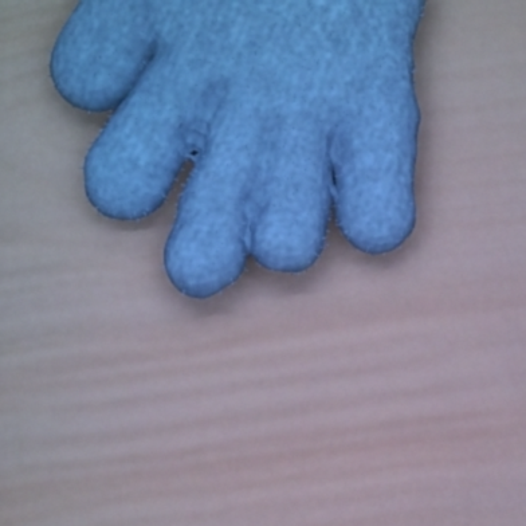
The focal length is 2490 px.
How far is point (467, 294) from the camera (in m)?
0.55
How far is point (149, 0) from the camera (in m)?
0.55
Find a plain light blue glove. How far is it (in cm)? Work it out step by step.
Position in the image: (297, 105)
Opposite edges: (88, 150), (417, 150)
Apparent size = 417 - 88 = 329 px
True size: about 7.2 cm
Depth = focal length * true size / apparent size = 2490 * 7.2 / 329 = 54.5 cm
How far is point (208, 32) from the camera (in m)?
0.55
